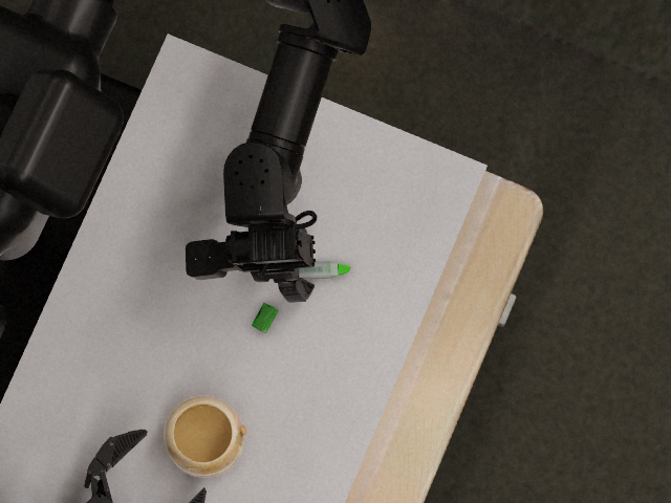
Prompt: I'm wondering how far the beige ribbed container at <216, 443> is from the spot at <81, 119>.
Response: 2.5 feet.

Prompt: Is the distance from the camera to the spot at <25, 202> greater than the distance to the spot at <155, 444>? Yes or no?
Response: No.

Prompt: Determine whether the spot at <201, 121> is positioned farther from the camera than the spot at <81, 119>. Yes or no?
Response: Yes.

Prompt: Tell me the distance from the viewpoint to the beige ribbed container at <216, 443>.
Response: 10.3 feet.

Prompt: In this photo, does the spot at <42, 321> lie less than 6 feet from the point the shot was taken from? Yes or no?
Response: No.

